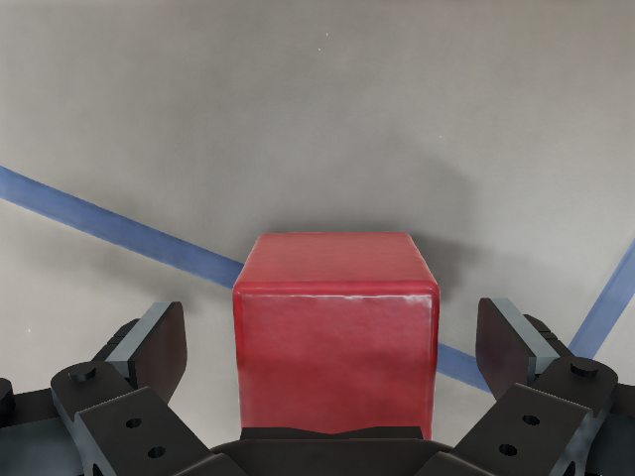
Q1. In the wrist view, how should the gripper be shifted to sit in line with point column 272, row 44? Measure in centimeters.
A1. Left by 1.8 cm and up by 8.1 cm

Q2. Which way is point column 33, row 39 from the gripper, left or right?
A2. Left

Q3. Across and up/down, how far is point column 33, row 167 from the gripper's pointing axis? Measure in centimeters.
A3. Left by 9.5 cm and up by 4.4 cm

